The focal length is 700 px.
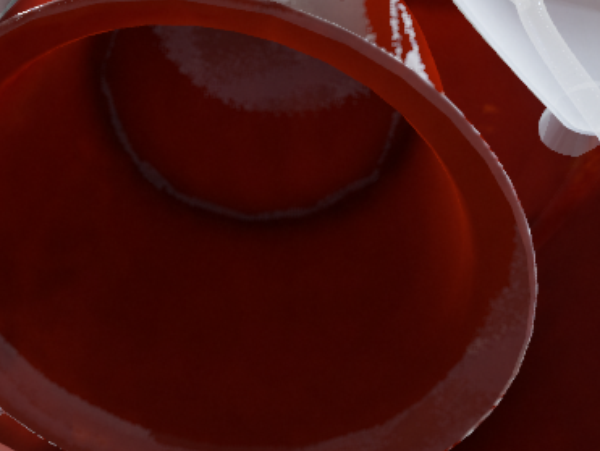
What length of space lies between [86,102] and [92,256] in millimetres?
35

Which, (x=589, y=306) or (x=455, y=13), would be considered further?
(x=455, y=13)

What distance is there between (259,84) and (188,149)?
0.03m

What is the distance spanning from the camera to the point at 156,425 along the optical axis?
0.421ft

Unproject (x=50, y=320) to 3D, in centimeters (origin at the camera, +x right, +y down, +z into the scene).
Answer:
(-4.6, 1.8, 12.7)

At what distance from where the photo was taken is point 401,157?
6.18 inches

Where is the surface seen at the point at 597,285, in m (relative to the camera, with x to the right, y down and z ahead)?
(0.055, 0.011, 0.146)

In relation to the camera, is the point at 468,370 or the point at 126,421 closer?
the point at 468,370

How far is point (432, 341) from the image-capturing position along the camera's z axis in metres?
0.12

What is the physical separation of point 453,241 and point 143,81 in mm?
79

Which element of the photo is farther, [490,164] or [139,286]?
[139,286]

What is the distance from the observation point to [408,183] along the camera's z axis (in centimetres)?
15.0

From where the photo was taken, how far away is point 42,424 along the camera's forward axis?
12.1cm

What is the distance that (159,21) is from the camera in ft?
0.26

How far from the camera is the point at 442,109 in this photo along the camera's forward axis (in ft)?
0.26

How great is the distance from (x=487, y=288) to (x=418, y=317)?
0.03 metres

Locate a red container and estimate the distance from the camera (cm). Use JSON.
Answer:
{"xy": [298, 157], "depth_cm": 16.3}

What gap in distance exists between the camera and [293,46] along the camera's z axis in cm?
7.9
